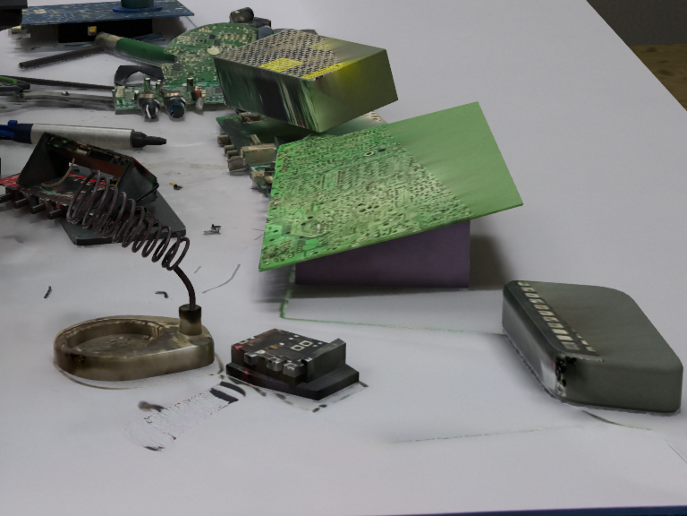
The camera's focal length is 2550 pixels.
The range from the camera to the small dark circuit module near x=270, y=361 is 1.6 m.
The picture puts the metal power supply near x=325, y=97 at a depth of 1.9 m.
Between pixel x=284, y=233 and the small dark circuit module near x=270, y=361, the distance is 0.2 m.
